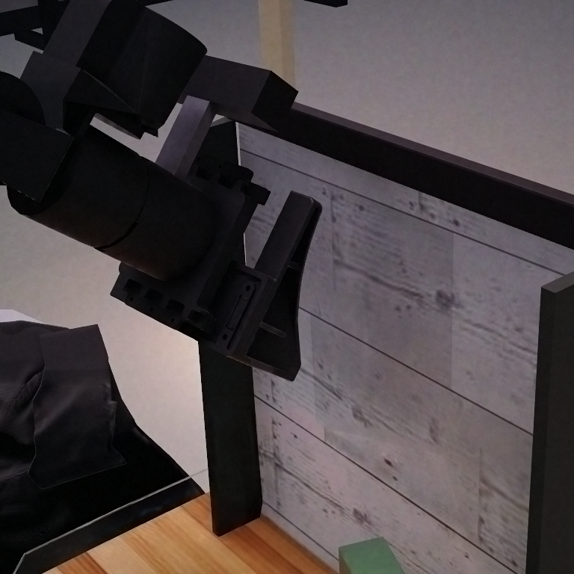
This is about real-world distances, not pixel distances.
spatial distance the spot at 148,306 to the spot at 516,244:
212mm.
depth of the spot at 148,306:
636mm.
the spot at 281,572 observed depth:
869mm.
